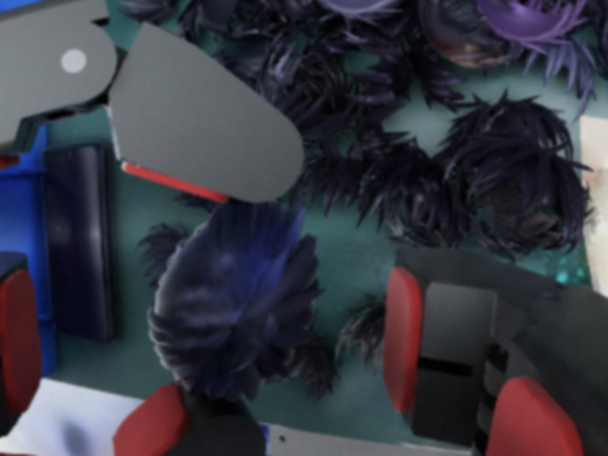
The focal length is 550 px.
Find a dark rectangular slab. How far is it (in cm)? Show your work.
Position in the image: (78, 192)
Endpoints: (73, 143), (84, 340)
Size in pixels = √((84 - 73)² + (340 - 143)²) = 197 px
Actual size ≈ 16.4 cm
Distance from the camera = focal length · actual size / size in pixels = 550 · 16.4 / 197 = 45.8 cm
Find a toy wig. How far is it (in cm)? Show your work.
Position in the image: (199, 342)
Endpoints: (155, 299), (315, 299)
Size in pixels = 315 - 155 = 160 px
Actual size ≈ 4.6 cm
Distance from the camera = focal length · actual size / size in pixels = 550 · 4.6 / 160 = 15.8 cm
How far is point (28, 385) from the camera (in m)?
0.134
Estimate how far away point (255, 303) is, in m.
0.141
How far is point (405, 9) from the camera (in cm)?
24.9
